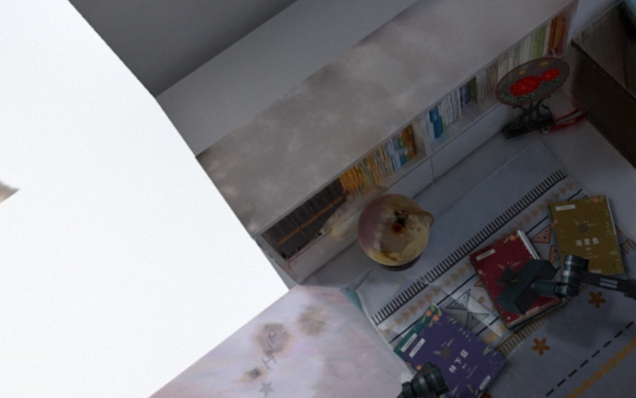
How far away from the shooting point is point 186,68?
330.5 centimetres

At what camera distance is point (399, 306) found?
2.01 m

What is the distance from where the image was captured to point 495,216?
204.0 cm

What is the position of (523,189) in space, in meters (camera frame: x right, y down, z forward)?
(0.608, -0.027, 2.050)

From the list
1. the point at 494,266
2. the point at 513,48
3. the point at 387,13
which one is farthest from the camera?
the point at 387,13

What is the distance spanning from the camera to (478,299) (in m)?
1.97

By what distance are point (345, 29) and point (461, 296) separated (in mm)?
1682

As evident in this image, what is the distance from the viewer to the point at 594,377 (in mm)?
1825

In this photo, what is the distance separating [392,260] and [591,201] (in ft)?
2.03

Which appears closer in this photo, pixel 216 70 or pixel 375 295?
pixel 375 295

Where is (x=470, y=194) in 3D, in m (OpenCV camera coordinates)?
(0.457, -0.014, 2.081)

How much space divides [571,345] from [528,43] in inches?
32.40

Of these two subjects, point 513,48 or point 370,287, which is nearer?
point 513,48

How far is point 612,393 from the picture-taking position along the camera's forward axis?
1.80 meters

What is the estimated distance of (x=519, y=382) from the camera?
1.86 meters

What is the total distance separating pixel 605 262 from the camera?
6.244 feet

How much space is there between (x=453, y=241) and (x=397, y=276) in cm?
19.3
